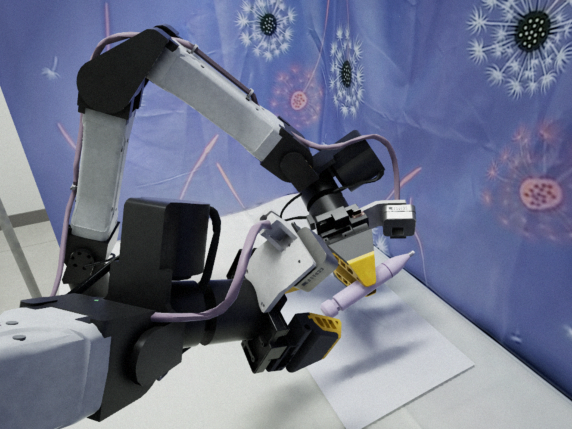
Need depth of the light purple tapered cylinder at (x=386, y=271) from the camera. [meters] Answer in JSON.
Answer: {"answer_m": 0.500}
Need depth of the spot at (x=102, y=396) from the camera. [meters] Answer in JSON.
Answer: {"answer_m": 0.222}
Need depth of the spot at (x=153, y=276) from the camera. [meters] Answer in JSON.
Answer: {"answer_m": 0.289}
Need depth of the spot at (x=401, y=419) from the camera. [meters] Answer in JSON.
Answer: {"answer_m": 0.485}
Need depth of the spot at (x=319, y=328) from the camera. [meters] Answer in JSON.
Answer: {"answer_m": 0.364}
Need depth of the spot at (x=261, y=143) from the camera. [meters] Answer in JSON.
Answer: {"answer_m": 0.531}
